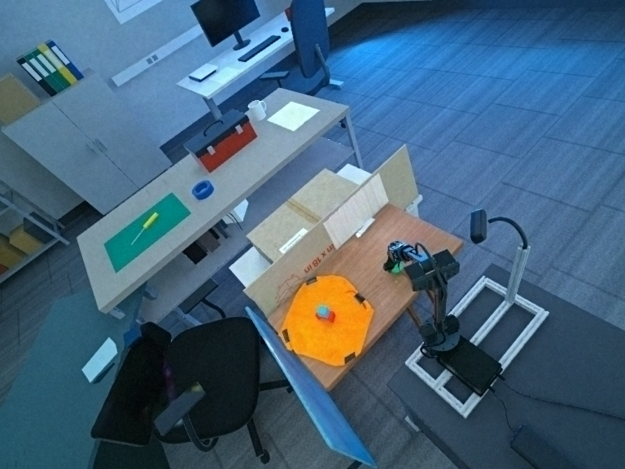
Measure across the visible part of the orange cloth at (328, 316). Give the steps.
Physical size: about 29.3 cm
Opposite edges: (314, 358), (342, 276)
Size in pixels = sqrt((342 - 314)^2 + (358 - 276)^2) = 87 px
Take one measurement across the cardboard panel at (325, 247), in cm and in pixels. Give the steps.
Physical size: about 82.2 cm
Opposite edges: (259, 307), (412, 170)
Size in pixels = sqrt((412 - 259)^2 + (307 - 170)^2) = 205 px
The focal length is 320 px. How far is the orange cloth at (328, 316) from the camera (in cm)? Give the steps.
Distance = focal length * physical size / size in pixels = 320 * 29.3 / 87 = 107.8 cm
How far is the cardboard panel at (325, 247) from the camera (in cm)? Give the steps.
Distance = focal length * physical size / size in pixels = 320 * 82.2 / 205 = 128.3 cm
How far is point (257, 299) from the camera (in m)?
1.096
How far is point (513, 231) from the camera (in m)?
1.803
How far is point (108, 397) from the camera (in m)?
1.199
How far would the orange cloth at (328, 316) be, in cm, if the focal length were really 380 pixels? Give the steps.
Distance = focal length * physical size / size in pixels = 380 * 29.3 / 87 = 128.0 cm
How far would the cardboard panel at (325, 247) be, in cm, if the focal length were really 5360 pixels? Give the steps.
Distance = focal length * physical size / size in pixels = 5360 * 82.2 / 205 = 2149.2 cm
